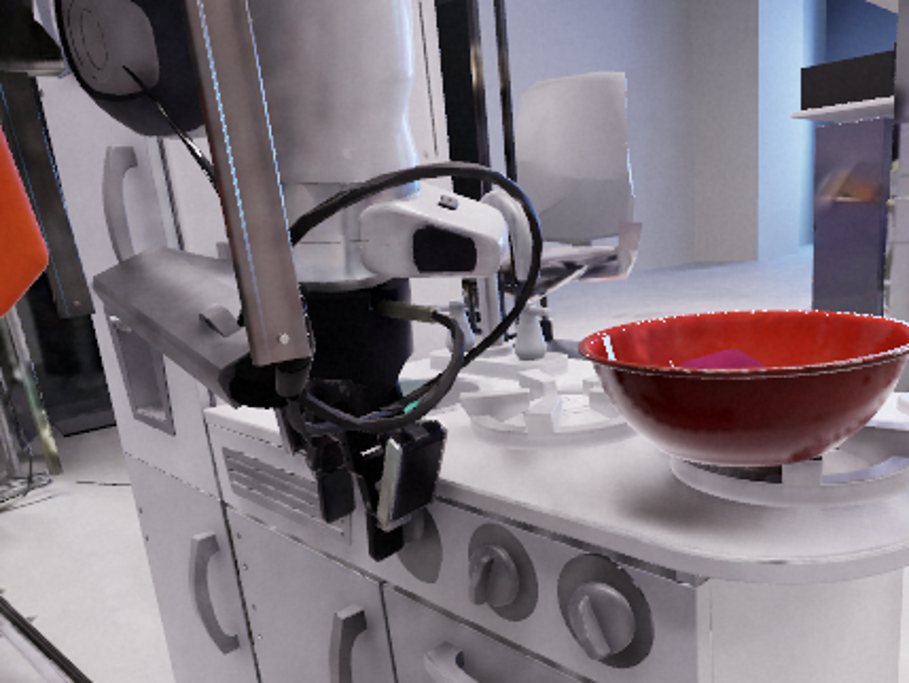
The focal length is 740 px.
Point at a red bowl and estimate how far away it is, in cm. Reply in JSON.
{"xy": [727, 412], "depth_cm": 29.8}
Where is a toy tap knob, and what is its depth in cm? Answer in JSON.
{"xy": [532, 351], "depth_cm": 66.9}
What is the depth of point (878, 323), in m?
0.37
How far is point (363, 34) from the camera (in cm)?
31.1
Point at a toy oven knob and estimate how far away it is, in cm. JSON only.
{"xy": [604, 609], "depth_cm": 35.4}
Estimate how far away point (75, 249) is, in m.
0.41
